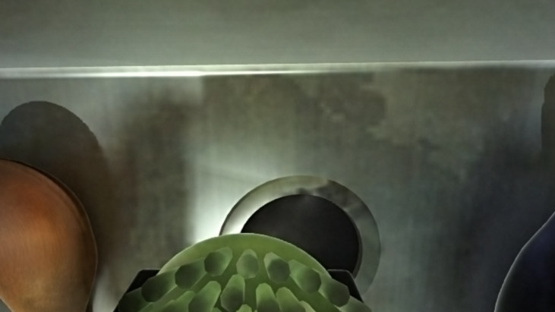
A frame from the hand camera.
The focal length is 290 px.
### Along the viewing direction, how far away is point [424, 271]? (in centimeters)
19.4

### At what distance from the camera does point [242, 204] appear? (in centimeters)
17.4

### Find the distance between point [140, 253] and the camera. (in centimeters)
17.6

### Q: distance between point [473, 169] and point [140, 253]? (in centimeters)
20.9

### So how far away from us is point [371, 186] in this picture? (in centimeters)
17.9

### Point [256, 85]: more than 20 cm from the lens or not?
No.

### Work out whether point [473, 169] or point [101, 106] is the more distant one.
point [473, 169]

